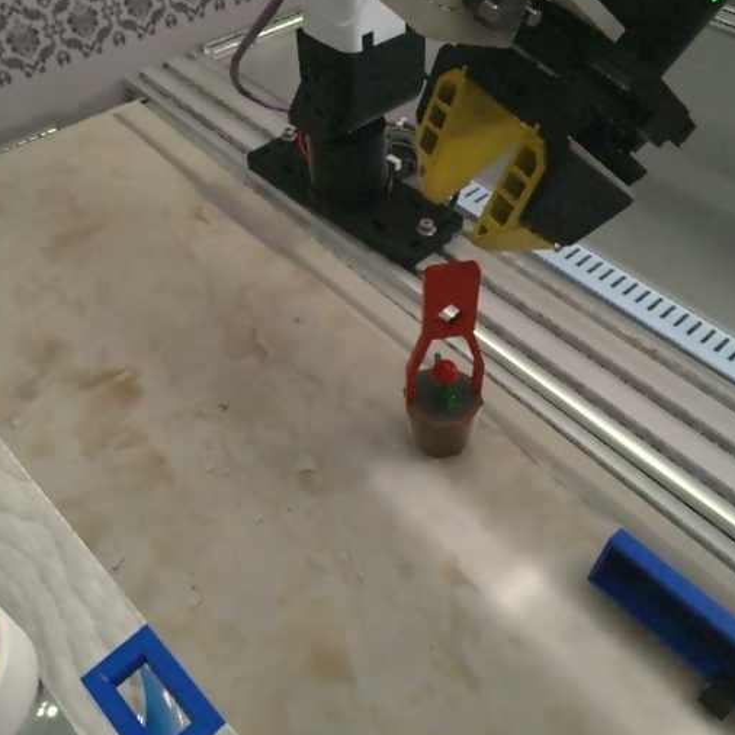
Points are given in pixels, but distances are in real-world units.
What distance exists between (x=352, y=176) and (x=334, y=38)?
0.12 metres

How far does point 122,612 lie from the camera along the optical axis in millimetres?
156

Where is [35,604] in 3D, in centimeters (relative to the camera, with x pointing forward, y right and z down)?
(15.7, -6.7, 4.8)

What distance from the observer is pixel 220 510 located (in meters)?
0.44

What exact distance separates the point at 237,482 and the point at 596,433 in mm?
222

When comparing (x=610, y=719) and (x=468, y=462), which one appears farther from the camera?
(x=468, y=462)

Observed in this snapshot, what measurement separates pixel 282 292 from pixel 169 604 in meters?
0.24

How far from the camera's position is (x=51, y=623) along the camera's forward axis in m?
0.15

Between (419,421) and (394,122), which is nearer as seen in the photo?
(419,421)

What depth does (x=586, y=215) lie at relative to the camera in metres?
0.32

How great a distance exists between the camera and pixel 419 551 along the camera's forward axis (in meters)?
0.42

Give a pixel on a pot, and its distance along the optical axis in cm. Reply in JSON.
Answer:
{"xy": [435, 416], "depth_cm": 43.0}

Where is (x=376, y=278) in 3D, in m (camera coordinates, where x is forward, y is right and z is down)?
(0.577, 0.007, -0.068)

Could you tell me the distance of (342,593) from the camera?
402 mm

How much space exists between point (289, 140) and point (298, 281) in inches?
6.96

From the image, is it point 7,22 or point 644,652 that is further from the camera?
point 7,22

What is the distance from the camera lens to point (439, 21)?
0.842ft

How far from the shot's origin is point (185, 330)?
0.53 metres
